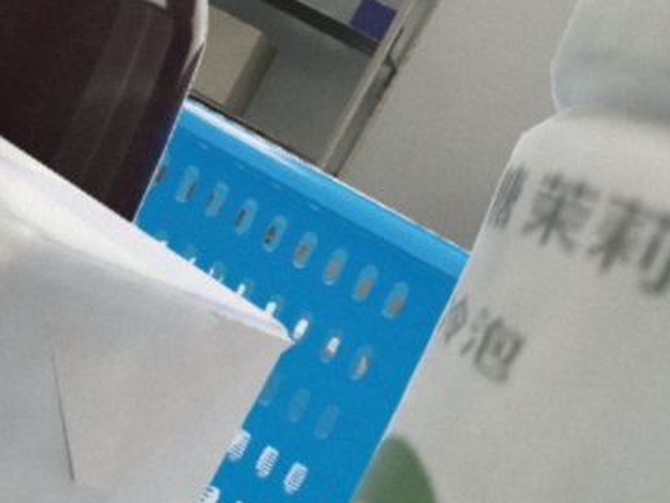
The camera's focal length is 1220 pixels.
Please tell me the depth of the point at (644,303) as seen from the camera. Use cm. Leave out the unit. -> 6.7
I'd like to know the distance between the point at (652,103) and the point at (405,312). Use cm. Leave out the unit. -> 19.8
What's the distance to the point at (234,284) from the camera position? Use cm. Leave out the unit. -> 27.6
Checking: how far is the point at (86,268) from the point at (644,303)? Use cm. Leave out the unit. -> 5.4
Is the point at (21,195) located more distant from the camera compared to the point at (652,103)? Answer yes or no. -> yes
quick check: the point at (51,296) or the point at (405,312) closer to cam? -> point at (51,296)
